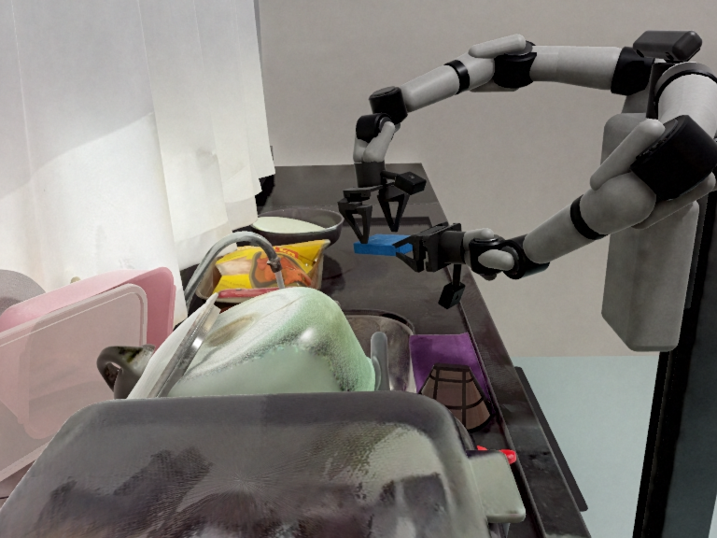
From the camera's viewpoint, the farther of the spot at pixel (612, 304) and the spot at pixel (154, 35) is the spot at pixel (612, 304).
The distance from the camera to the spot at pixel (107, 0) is 0.819 m.
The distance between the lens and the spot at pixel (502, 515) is 0.296 m.
